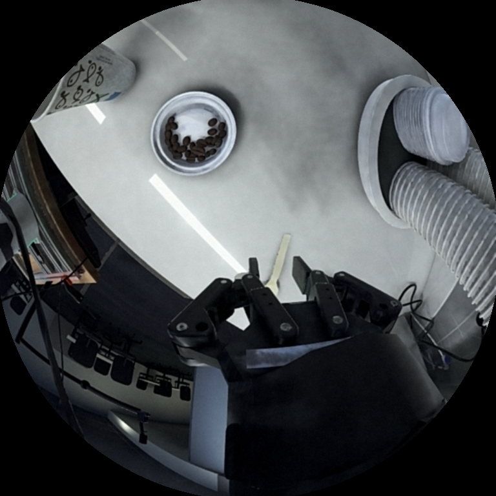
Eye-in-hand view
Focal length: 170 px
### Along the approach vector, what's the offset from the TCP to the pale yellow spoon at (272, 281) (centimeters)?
10.6 centimeters

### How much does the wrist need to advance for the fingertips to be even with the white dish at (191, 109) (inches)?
1.1 inches

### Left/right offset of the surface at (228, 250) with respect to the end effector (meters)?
0.053 meters to the left

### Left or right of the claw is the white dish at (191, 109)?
left

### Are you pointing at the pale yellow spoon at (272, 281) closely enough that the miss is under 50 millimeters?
no

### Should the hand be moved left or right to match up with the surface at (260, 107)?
left

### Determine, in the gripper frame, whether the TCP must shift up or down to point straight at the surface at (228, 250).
down

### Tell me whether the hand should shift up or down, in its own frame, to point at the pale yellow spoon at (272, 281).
down

